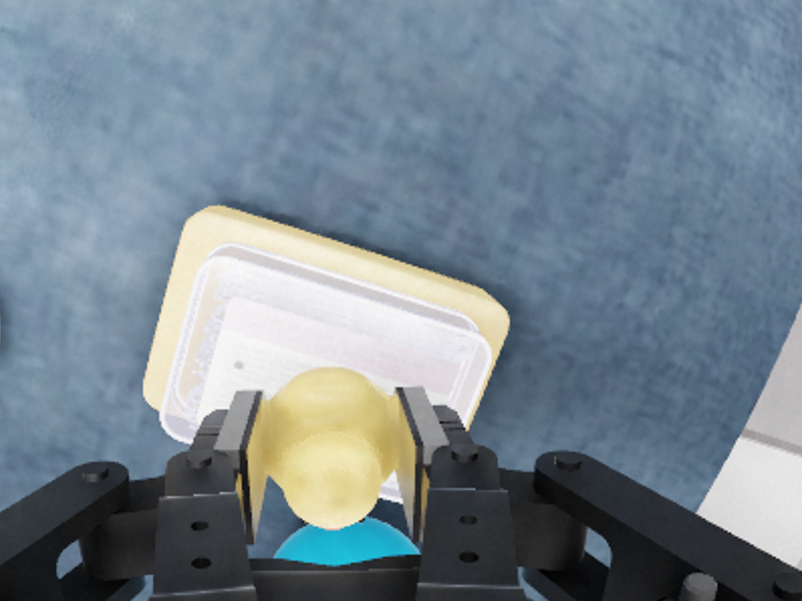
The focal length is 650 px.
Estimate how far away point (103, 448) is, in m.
0.248
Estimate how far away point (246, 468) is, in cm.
12.2
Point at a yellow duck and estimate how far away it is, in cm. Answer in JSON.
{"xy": [339, 432], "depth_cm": 14.1}
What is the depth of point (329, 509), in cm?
13.1
